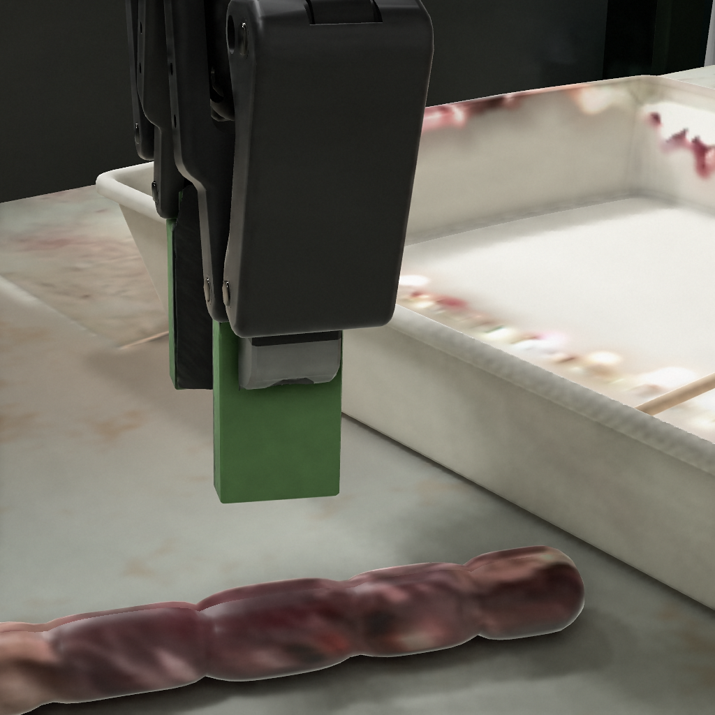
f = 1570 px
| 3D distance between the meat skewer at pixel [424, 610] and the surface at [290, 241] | 12.5 centimeters |
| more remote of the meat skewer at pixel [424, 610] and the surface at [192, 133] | the meat skewer at pixel [424, 610] |
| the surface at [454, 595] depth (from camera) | 34.7 centimeters |
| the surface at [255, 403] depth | 29.2 centimeters |
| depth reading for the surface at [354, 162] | 24.0 centimeters |
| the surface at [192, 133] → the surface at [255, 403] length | 5.3 centimeters |
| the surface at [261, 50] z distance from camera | 22.4 centimeters |
